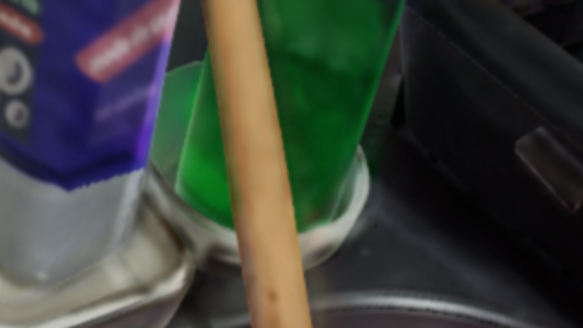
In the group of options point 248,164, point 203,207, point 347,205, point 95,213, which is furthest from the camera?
point 347,205

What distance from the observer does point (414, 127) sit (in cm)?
54.6

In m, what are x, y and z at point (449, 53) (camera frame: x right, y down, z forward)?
(0.060, -0.042, 0.500)

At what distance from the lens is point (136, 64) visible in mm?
403

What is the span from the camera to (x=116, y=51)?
390mm

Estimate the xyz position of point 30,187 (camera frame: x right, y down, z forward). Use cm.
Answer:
(-8.2, 0.8, 40.1)

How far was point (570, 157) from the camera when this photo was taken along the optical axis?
1.479ft

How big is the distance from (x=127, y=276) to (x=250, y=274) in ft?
0.253

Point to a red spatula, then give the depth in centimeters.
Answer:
[263,230], 40.2 centimeters

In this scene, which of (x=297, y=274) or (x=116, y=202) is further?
(x=116, y=202)

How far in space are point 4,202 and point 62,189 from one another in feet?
0.063

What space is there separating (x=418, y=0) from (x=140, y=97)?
0.110m

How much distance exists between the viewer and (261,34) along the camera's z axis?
404 mm

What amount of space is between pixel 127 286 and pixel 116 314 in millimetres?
42

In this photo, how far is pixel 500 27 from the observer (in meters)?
0.444

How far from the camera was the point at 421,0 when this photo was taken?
1.510 ft

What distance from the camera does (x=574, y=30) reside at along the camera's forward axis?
60.1 centimetres

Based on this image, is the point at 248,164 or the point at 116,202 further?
the point at 116,202
